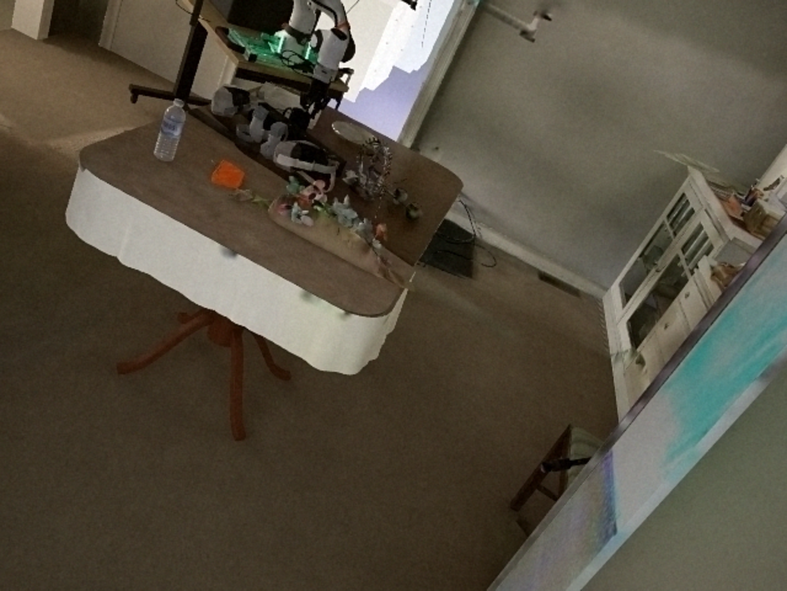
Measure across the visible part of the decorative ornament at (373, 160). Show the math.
Actual size ≈ 21.6 cm
Opposite edges: (357, 194), (383, 142)
Size in the image = √((383 - 357)² + (194 - 142)²) = 58 px
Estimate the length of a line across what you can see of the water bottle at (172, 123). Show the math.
Actual size ≈ 19.4 cm
Opposite edges: (162, 159), (179, 99)
Size in the image = √((179 - 162)² + (159 - 99)²) = 62 px
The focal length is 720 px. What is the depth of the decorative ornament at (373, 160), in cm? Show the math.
Distance from the camera = focal length × actual size / size in the image = 720 × 21.6 / 58 = 268.1 cm
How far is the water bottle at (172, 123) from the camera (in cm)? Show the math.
Distance from the camera = focal length × actual size / size in the image = 720 × 19.4 / 62 = 225.3 cm
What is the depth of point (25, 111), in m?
3.758
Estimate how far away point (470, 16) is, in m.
4.378
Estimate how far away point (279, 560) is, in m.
2.195
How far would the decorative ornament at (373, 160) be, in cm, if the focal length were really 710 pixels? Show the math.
Distance from the camera = focal length × actual size / size in the image = 710 × 21.6 / 58 = 264.4 cm
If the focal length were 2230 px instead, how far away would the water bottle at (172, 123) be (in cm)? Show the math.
Distance from the camera = focal length × actual size / size in the image = 2230 × 19.4 / 62 = 697.8 cm
